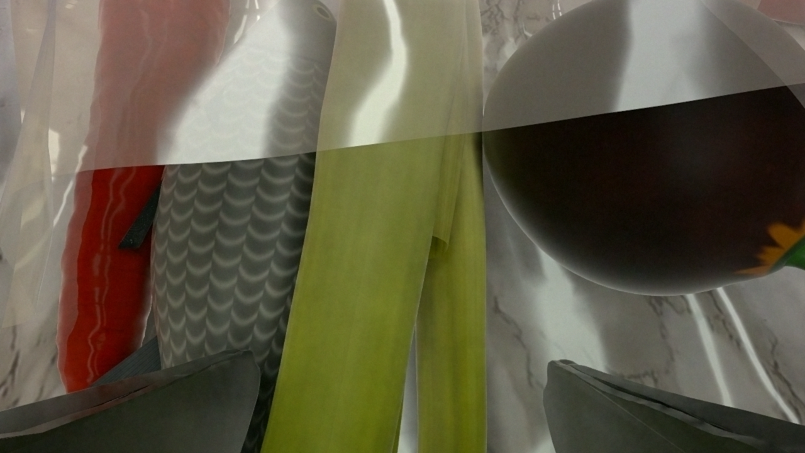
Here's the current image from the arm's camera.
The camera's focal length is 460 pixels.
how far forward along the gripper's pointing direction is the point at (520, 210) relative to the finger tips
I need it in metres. I'd say 0.035 metres.
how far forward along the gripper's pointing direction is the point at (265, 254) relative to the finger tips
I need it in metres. I'd say 0.031 metres.
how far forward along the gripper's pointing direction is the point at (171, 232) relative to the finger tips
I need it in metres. I'd say 0.034 metres.
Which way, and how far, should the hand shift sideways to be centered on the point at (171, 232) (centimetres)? Maybe 6.0 centimetres to the left.
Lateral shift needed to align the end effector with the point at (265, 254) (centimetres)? Roughly 3.5 centimetres to the left for the point at (265, 254).
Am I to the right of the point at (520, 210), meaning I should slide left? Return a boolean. false
